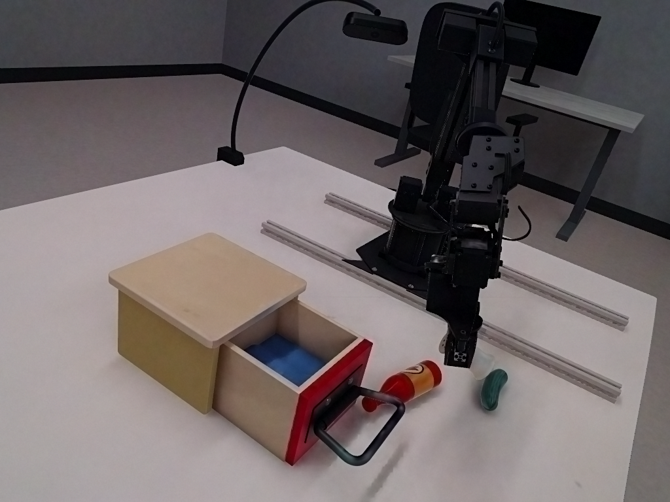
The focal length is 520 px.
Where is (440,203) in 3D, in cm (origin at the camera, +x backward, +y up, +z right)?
(-77.7, 7.2, 15.9)

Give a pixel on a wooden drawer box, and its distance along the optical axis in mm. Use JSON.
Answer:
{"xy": [181, 308], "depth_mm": 492}

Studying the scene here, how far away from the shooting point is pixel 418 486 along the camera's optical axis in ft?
1.625

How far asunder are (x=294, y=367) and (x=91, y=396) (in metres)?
0.202

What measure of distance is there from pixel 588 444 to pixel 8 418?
60.6 centimetres

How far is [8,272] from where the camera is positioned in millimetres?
654

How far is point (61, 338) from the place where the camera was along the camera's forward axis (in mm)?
571

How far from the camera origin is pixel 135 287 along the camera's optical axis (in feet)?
1.662

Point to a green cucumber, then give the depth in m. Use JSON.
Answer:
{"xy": [495, 379], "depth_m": 0.625}

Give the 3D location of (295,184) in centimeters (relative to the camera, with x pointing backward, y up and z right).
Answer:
(-110.6, 14.4, -8.5)

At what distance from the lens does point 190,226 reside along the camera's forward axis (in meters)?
0.852

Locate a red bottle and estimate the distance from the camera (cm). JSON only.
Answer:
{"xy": [411, 382], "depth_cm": 57.7}

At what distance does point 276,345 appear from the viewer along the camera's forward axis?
57.9 cm

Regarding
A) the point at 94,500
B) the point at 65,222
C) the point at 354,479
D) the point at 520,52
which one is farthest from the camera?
the point at 65,222

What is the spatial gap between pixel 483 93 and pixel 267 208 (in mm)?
538

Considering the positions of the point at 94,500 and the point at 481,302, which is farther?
the point at 481,302

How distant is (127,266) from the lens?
0.535 metres

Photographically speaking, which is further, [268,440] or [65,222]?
[65,222]

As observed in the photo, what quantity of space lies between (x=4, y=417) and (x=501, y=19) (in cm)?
62.4

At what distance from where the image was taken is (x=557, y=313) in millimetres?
843
